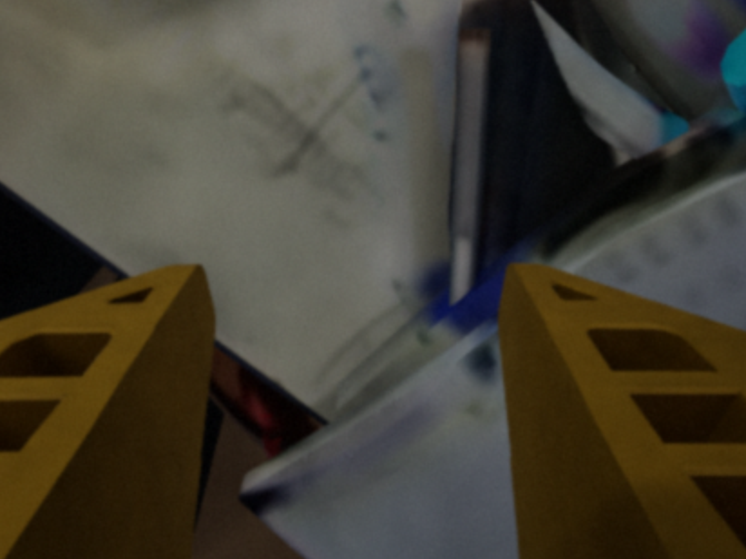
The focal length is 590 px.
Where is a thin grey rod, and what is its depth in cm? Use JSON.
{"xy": [469, 96], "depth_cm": 12.3}
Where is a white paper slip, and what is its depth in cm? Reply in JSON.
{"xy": [649, 120], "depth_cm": 12.9}
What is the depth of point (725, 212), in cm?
11.5
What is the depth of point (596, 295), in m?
0.076
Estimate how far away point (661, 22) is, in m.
0.126
